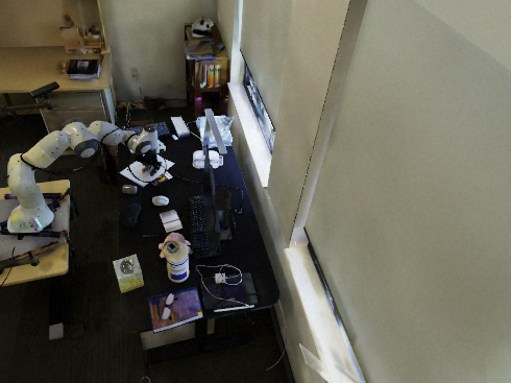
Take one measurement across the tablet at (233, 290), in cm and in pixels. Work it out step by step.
Physical span ≈ 27.2 cm
Edge pixels: (201, 294), (254, 288)
Span in pixels = √((254 - 201)² + (294 - 288)²) = 53 px
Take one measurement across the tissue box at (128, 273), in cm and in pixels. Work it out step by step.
Physical span ≈ 16.2 cm
Edge pixels: (123, 257), (133, 288)
Span in pixels = √((133 - 123)² + (288 - 257)²) = 33 px
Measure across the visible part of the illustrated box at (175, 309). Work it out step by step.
Physical span ≈ 23.9 cm
Edge pixels: (150, 315), (201, 303)
Span in pixels = √((201 - 150)² + (315 - 303)²) = 52 px
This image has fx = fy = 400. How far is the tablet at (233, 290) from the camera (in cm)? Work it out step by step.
Depth = focal length · physical span / span in pixels = 400 · 27.2 / 53 = 205.3 cm
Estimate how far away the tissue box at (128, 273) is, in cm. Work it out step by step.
Depth = focal length · physical span / span in pixels = 400 · 16.2 / 33 = 196.4 cm
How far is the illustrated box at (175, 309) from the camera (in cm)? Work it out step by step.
Depth = focal length · physical span / span in pixels = 400 · 23.9 / 52 = 183.8 cm
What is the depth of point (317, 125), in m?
1.648
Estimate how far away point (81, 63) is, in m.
3.318
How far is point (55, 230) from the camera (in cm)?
215.5
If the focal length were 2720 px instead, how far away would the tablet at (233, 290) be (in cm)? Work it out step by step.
Depth = focal length · physical span / span in pixels = 2720 · 27.2 / 53 = 1395.9 cm
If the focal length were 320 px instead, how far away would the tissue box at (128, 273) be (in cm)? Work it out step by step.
Depth = focal length · physical span / span in pixels = 320 · 16.2 / 33 = 157.1 cm
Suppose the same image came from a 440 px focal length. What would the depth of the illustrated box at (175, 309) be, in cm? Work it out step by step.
Depth = focal length · physical span / span in pixels = 440 · 23.9 / 52 = 202.2 cm
